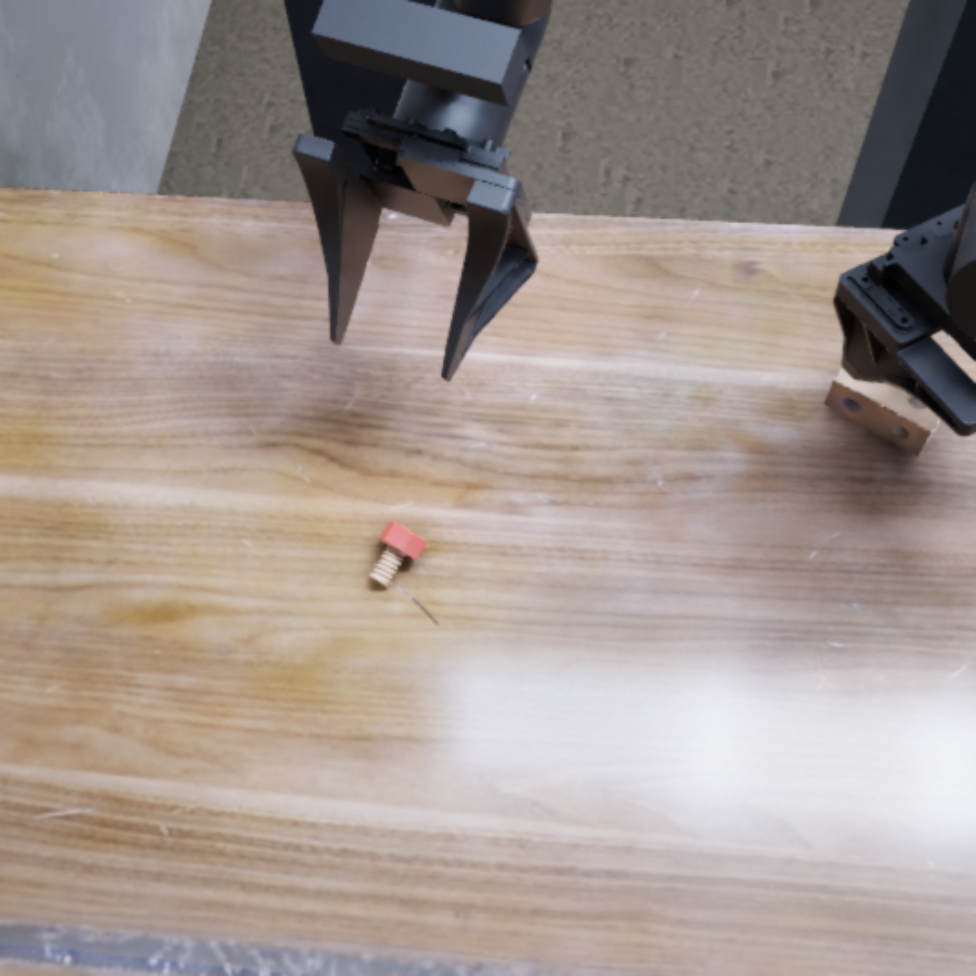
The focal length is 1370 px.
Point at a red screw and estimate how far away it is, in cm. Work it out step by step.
Position in the image: (400, 546)
Opposite edges: (378, 581), (408, 530)
Span in pixels = sqrt((408 - 378)^2 + (581 - 530)^2) = 59 px
True span ≈ 3.4 cm
Distance = focal length * true span / span in pixels = 1370 * 3.4 / 59 = 78.9 cm
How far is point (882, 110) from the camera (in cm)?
124.8
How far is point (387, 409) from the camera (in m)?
0.835
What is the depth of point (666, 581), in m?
0.772
